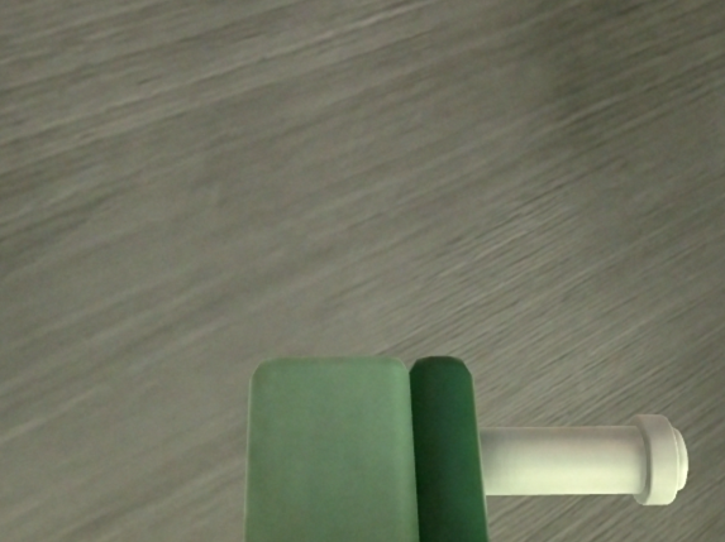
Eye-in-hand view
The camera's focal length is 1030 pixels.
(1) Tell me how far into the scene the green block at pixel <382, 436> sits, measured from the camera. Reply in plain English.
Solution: From where the picture was taken, the green block at pixel <382, 436> is about 0.126 m away.
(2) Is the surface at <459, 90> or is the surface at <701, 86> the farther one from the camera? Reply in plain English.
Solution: When the surface at <459, 90> and the surface at <701, 86> are compared by camera distance, the farther is the surface at <701, 86>.
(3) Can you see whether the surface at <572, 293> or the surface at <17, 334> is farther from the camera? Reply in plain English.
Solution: Given the surface at <572, 293> and the surface at <17, 334>, the farther one from the lens is the surface at <572, 293>.
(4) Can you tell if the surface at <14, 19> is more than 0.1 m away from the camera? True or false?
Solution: true
